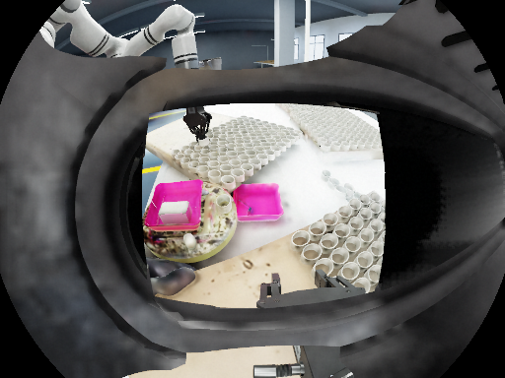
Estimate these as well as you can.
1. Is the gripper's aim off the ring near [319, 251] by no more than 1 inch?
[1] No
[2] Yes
1
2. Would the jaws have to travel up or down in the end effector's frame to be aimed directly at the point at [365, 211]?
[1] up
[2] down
1
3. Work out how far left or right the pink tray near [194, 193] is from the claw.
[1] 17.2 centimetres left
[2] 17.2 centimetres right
1
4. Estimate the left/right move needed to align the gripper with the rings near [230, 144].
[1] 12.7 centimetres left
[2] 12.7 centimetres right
1
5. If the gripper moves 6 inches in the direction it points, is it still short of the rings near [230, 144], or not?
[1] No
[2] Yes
2
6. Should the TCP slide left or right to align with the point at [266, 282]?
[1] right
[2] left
2
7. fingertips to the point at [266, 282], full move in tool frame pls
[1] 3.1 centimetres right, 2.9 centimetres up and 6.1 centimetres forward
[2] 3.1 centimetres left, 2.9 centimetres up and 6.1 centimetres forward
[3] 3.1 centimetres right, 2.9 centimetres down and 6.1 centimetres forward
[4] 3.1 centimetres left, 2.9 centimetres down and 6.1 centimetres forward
4
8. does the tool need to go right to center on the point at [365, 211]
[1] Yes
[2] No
1
